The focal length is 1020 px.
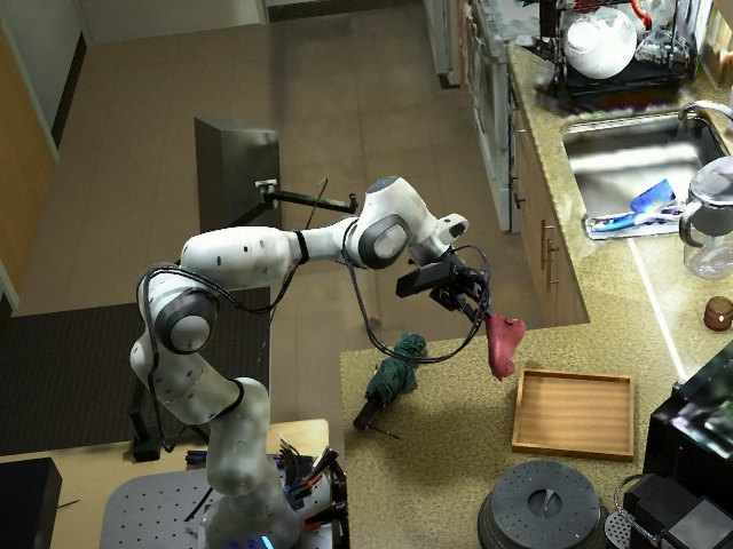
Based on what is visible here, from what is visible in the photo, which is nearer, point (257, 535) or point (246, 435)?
point (246, 435)

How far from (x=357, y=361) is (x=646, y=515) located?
844 millimetres

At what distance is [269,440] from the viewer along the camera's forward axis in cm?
244.0

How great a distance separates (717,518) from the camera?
1741mm

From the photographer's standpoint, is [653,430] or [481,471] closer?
[653,430]

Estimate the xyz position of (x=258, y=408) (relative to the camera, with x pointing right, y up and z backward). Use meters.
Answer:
(-0.210, -0.262, -1.978)

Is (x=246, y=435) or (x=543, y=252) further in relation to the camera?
(x=543, y=252)

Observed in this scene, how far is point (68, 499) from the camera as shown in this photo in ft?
7.806

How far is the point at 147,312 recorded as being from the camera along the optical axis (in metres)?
1.688

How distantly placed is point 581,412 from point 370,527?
530 mm

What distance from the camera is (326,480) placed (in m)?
2.326

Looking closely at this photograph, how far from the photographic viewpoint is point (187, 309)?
170.9cm

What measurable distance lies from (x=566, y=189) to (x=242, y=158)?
1300mm

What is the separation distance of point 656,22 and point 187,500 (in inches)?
77.72

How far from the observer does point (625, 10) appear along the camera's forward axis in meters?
3.077

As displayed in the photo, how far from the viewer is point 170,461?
7.965 feet

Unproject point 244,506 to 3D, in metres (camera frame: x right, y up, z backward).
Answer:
(-0.246, -0.468, -2.054)
